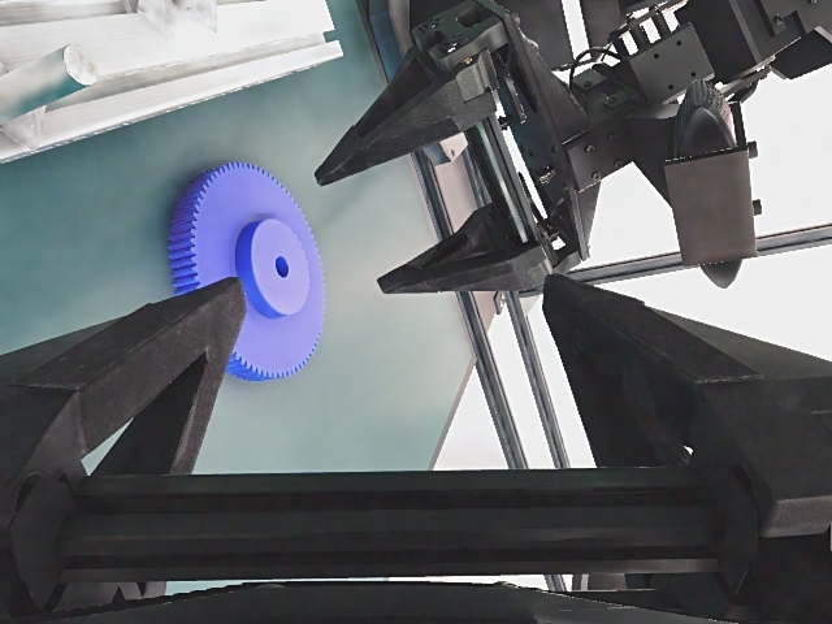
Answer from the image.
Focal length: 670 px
* **L/R of pixel (692,102) w.r.t. gripper:** Right
* **the large blue gear located at (235,224) lateral offset from the fingertips:** Left 0.088 metres
* **pixel (64,104) vs pixel (694,91) closer to fingers:** Pixel (694,91)
* **range to the large blue gear located at (235,224):** 0.357 metres
* **forward reach from fingertips to pixel (692,102):** 0.100 metres
